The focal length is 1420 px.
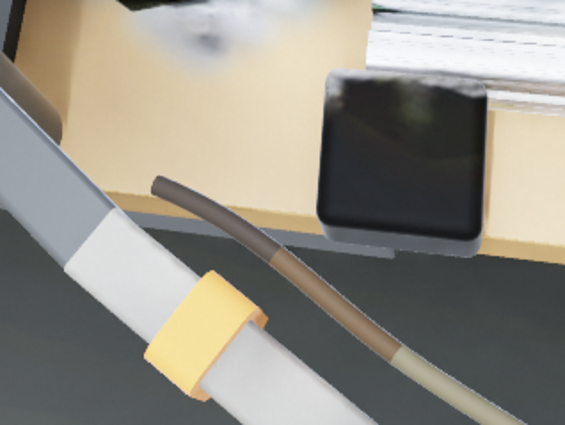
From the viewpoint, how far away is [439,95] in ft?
1.776

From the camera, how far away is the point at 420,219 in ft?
1.750

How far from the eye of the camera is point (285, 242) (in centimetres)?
117.7

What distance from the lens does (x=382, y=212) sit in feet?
1.756

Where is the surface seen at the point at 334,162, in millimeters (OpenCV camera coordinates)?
(20, -19, 541)

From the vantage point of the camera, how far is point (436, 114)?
0.540m

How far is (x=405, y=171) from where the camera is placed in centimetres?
53.7

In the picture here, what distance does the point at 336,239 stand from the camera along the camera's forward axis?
56.2cm

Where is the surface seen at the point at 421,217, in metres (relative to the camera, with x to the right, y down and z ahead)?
(0.052, 0.002, 0.533)

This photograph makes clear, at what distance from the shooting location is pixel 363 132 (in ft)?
1.778

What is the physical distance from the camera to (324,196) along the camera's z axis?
54.0 centimetres
